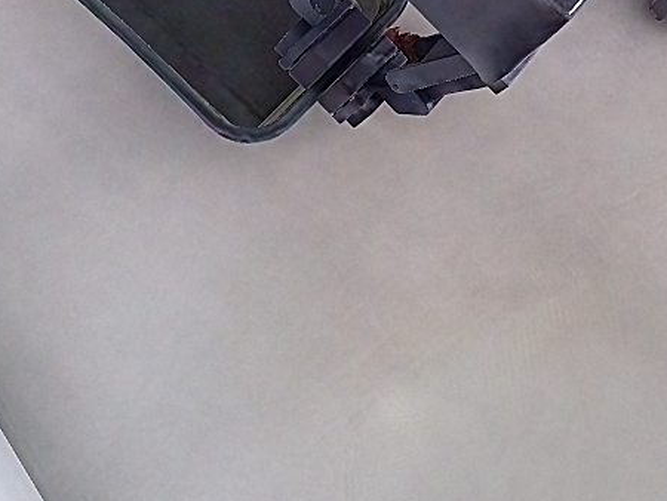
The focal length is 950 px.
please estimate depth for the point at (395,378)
Roughly 480 millimetres from the viewpoint.

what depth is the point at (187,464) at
Roughly 459 millimetres.

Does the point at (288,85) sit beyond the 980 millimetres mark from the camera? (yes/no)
no

